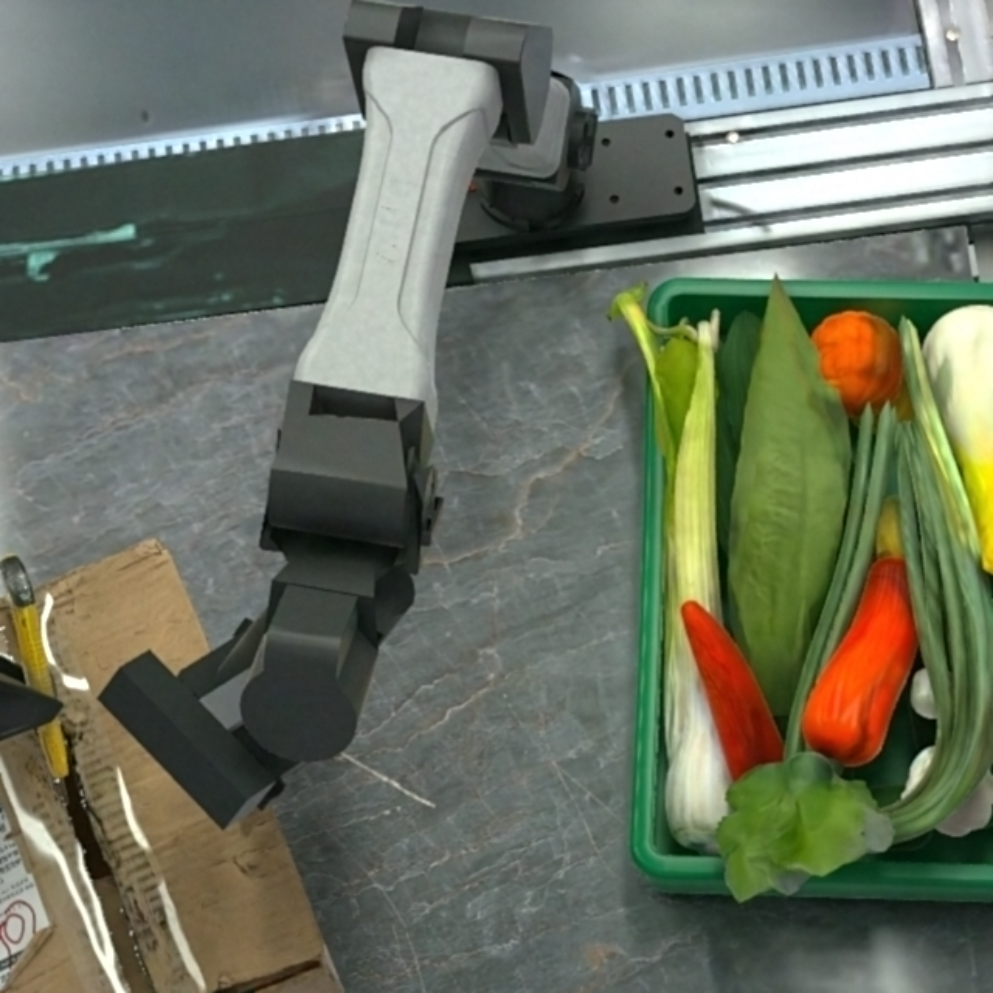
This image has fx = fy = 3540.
Input: Judging by the image, how wide do you think the green leafy vegetable at (801, 810) is?
Output: ~9 cm
Input: Depth to the green leafy vegetable at (801, 810), please.
Output: ~193 cm
